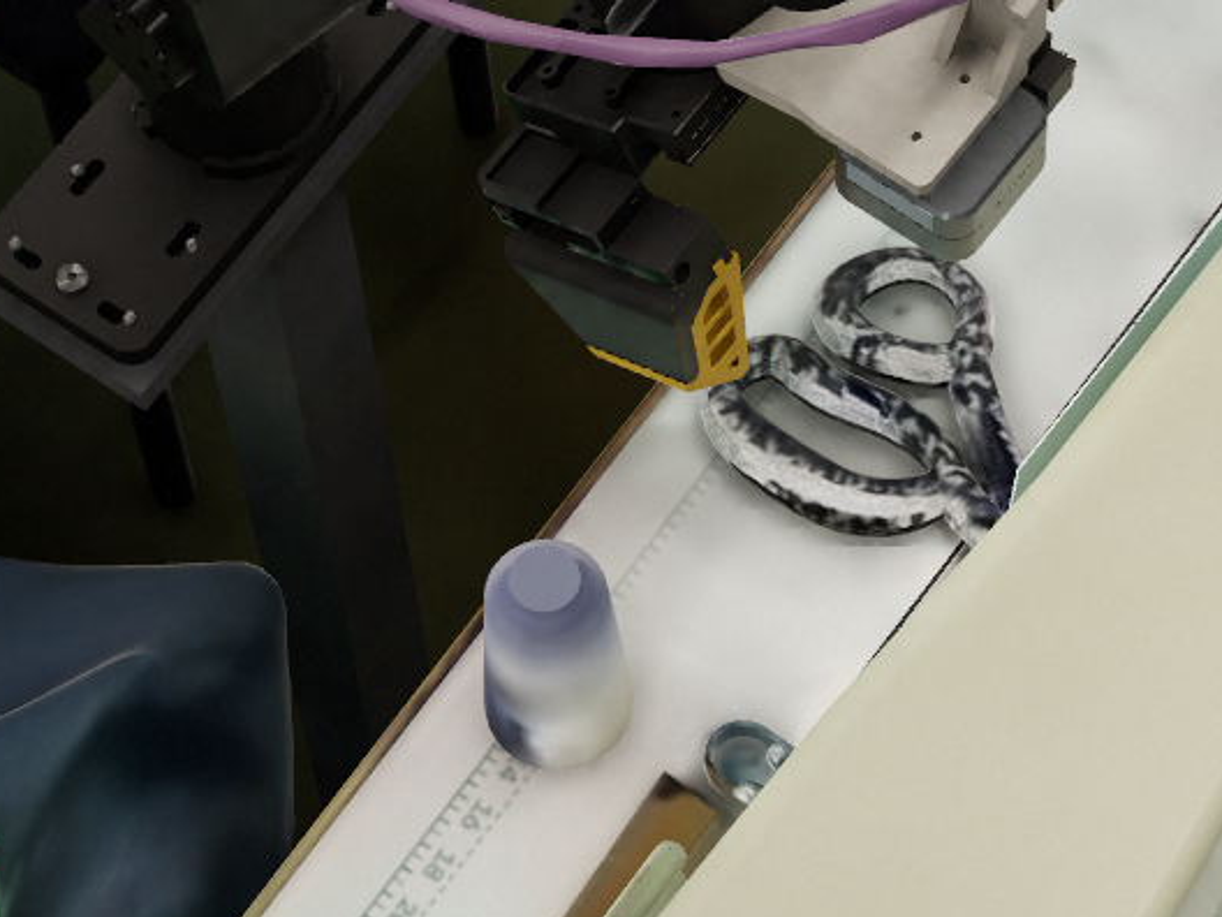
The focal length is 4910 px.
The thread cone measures 0.04 m across.
